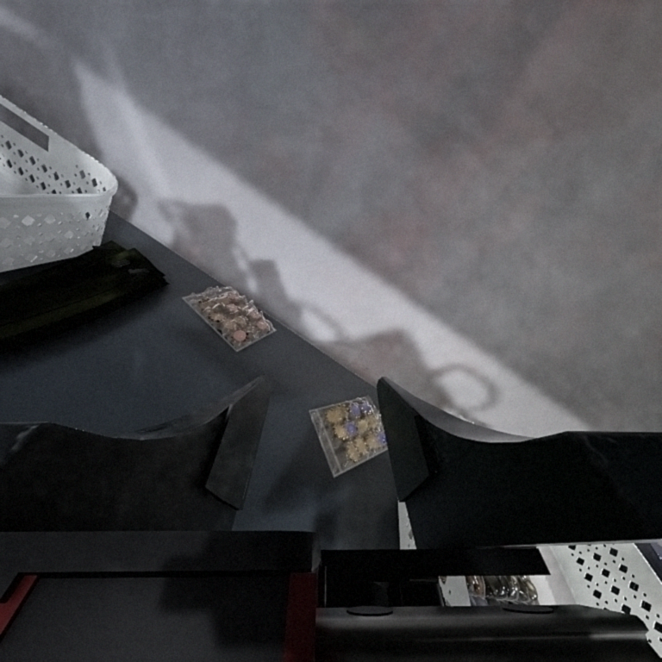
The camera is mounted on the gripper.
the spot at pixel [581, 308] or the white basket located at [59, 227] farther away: spot at pixel [581, 308]
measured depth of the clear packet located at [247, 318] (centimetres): 24.1
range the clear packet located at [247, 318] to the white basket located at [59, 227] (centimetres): 15.2
